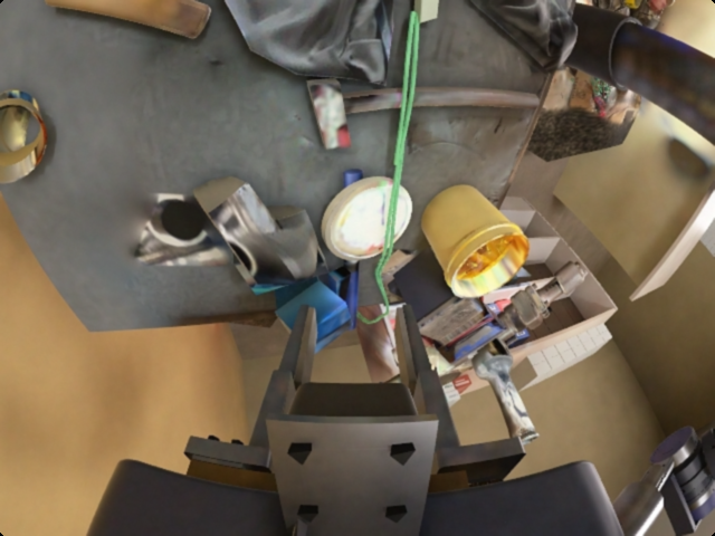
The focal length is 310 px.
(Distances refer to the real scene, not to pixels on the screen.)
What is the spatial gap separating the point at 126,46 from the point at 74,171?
13.9 cm

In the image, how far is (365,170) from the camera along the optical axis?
31.4cm

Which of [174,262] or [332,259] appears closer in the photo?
[174,262]

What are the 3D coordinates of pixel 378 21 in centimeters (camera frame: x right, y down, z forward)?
(1.7, -20.4, 19.6)

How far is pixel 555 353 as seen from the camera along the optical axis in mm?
1155

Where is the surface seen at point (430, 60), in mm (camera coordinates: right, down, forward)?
(69, -195, 237)

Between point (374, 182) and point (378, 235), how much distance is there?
78 millimetres

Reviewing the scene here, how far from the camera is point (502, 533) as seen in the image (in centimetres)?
4.6

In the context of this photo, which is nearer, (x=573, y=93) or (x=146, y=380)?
(x=146, y=380)

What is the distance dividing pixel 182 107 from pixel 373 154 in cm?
19.3

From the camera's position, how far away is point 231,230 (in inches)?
10.39

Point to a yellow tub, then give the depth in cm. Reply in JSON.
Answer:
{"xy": [473, 227], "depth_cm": 30.7}

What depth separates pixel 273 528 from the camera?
5.0 centimetres

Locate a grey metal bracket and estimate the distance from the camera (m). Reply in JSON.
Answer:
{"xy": [256, 246], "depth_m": 0.282}

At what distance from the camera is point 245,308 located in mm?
424

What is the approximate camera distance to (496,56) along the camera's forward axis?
24.1 centimetres

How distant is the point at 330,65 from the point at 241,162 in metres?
0.125

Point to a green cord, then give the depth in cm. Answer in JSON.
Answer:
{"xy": [426, 7], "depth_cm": 18.2}

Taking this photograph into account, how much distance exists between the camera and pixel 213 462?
6.8 cm

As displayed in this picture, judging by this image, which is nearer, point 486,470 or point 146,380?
point 486,470
